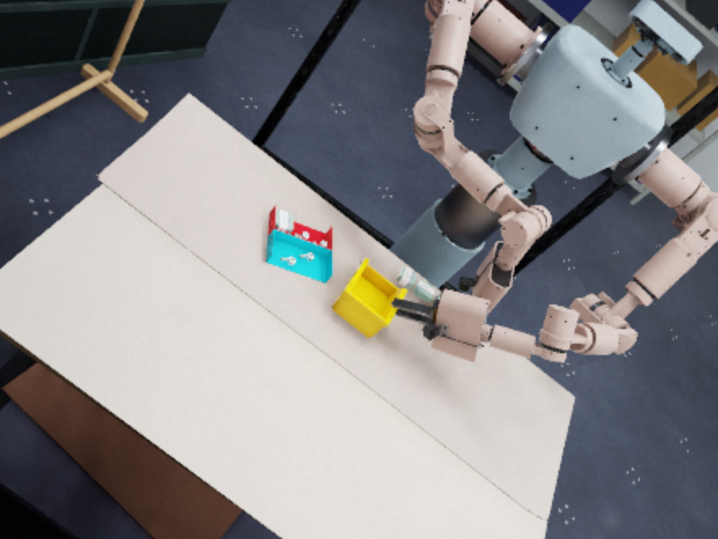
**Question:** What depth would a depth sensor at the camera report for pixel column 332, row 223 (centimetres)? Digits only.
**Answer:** 172

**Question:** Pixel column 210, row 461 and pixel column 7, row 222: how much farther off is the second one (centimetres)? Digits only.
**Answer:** 97

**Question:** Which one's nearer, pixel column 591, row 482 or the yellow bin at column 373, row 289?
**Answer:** yellow bin at column 373, row 289

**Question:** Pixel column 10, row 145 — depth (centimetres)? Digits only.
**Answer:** 235

